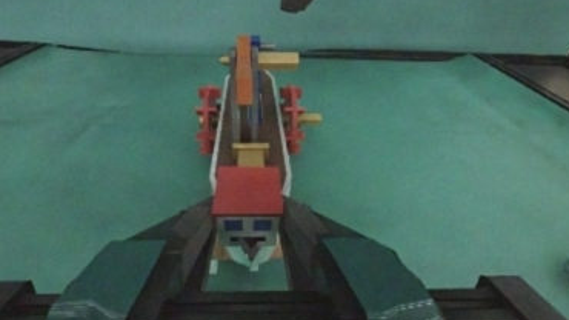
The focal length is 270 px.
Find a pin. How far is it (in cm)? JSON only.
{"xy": [266, 57], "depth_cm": 17.2}
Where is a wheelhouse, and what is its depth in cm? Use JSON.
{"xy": [243, 186], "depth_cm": 13.5}
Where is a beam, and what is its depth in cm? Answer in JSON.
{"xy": [242, 90], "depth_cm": 12.7}
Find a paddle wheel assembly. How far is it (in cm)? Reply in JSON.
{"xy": [292, 116], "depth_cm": 22.9}
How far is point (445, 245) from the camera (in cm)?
20.0
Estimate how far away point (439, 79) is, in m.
0.439
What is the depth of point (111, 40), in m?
0.495
